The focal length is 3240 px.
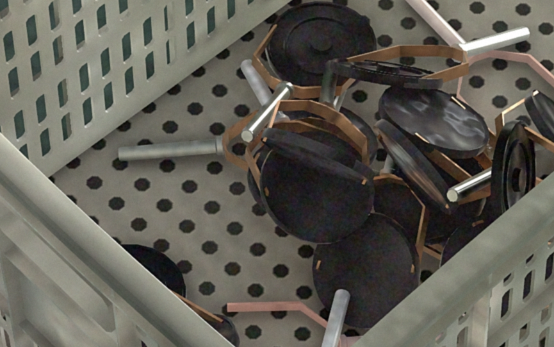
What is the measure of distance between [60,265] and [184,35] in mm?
311

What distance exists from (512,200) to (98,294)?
1.027ft

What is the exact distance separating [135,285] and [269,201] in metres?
0.28

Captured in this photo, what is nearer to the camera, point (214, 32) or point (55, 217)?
point (55, 217)

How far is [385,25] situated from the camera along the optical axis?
6.536ft

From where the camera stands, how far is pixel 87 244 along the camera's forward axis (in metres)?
1.58

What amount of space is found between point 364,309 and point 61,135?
208 mm

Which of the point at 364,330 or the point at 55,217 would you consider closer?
the point at 55,217

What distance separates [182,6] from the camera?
6.265 ft

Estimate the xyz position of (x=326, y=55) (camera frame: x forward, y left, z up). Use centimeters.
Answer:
(195.1, -3.0, 7.1)

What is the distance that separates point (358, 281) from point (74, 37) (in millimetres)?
214

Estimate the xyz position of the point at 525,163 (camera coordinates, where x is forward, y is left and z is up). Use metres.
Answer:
(1.846, -0.142, 0.005)

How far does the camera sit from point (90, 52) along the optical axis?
1868mm

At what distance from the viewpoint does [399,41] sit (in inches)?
78.18

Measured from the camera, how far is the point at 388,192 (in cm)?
188.8

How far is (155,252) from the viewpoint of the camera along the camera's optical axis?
1.89 metres

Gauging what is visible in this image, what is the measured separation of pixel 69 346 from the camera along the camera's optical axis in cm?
173.4

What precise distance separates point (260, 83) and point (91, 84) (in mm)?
102

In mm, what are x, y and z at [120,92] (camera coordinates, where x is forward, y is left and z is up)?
(1923, 93, 48)

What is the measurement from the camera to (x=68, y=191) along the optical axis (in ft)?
6.30
